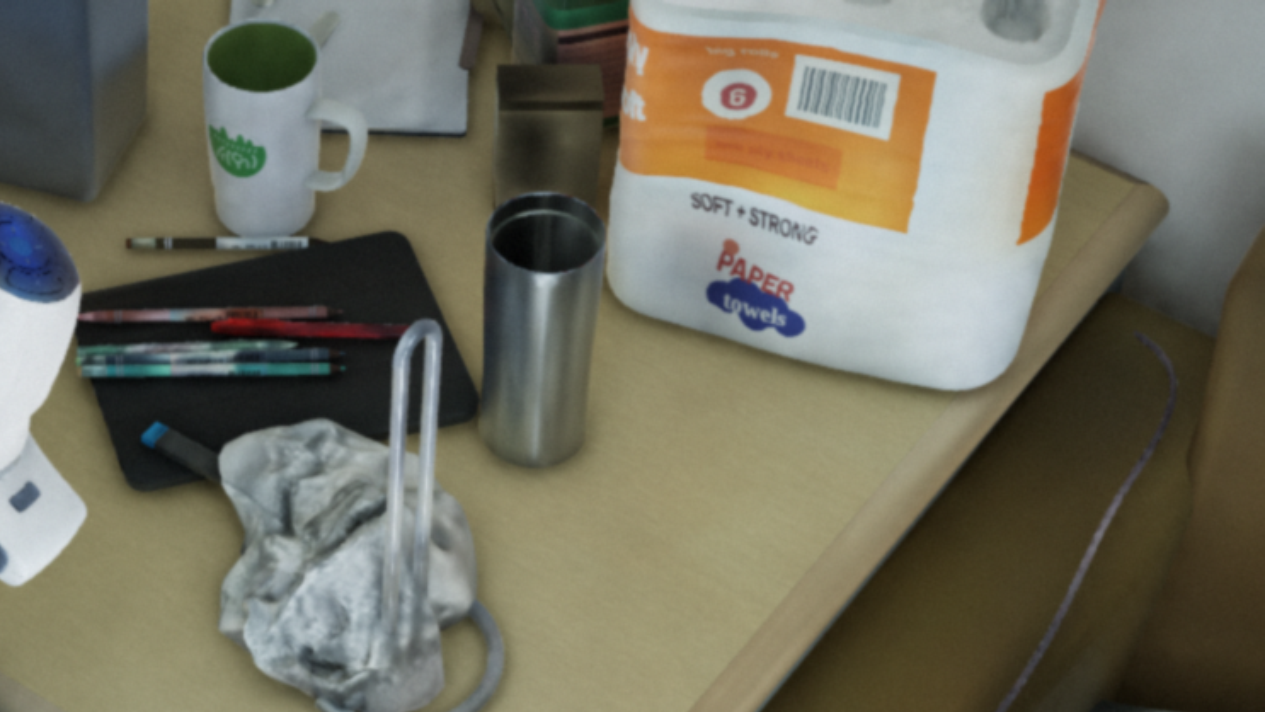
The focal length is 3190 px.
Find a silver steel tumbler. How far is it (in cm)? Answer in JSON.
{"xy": [567, 237], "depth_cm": 212.6}
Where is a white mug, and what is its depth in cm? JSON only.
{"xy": [273, 111], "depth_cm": 224.3}
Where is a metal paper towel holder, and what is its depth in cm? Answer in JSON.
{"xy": [395, 486], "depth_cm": 193.0}
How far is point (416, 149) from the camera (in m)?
2.41
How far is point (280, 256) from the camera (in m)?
2.32
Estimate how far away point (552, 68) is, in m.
2.31
